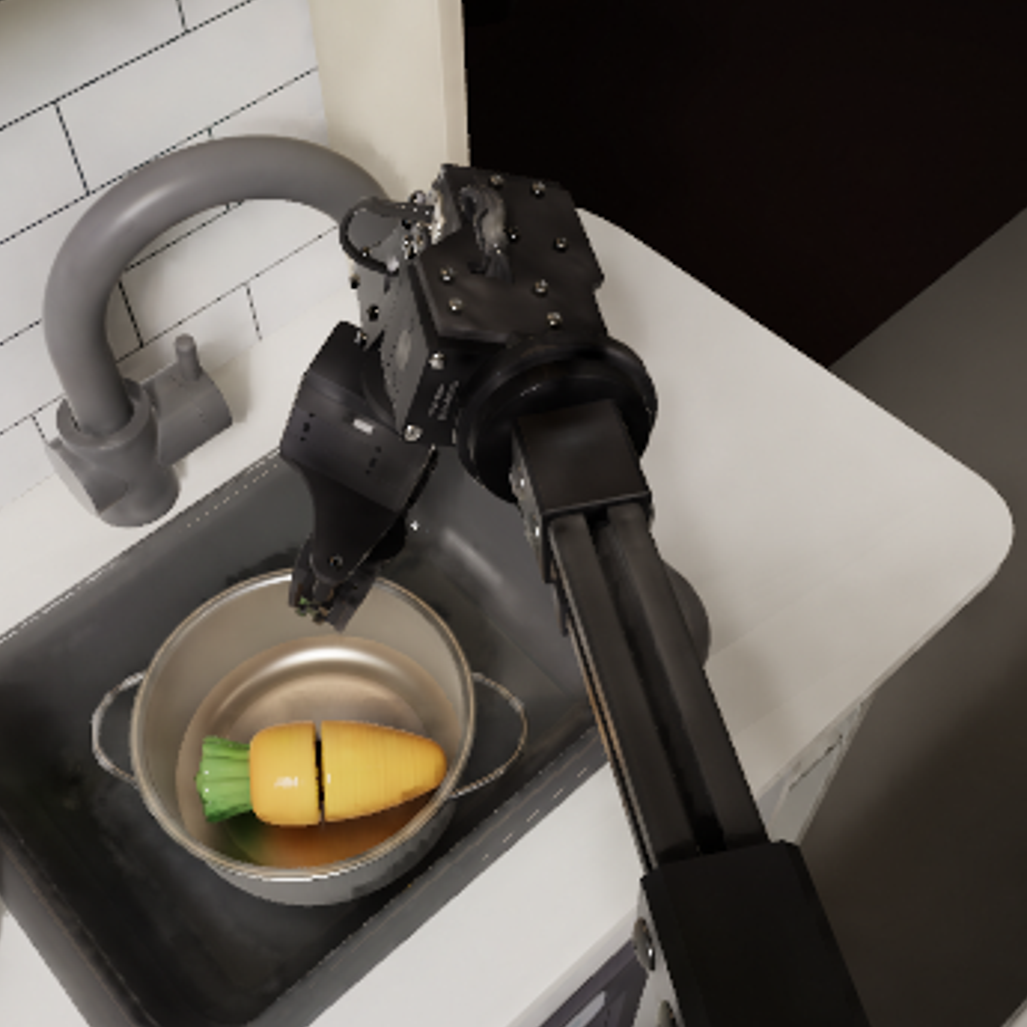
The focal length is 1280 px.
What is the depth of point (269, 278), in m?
0.511
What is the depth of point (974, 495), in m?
0.474
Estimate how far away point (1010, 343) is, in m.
1.235
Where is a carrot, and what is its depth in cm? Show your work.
Position in the image: (343, 781)
Opposite edges: (381, 726), (381, 808)
Apparent size = 808 - 726 = 82 px
True size ≈ 2.9 cm
Distance from the camera = focal length × true size / apparent size = 1280 × 2.9 / 82 = 45.3 cm
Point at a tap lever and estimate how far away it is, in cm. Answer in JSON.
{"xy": [186, 346], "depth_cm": 45.1}
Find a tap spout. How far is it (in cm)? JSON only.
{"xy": [328, 180], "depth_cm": 40.1}
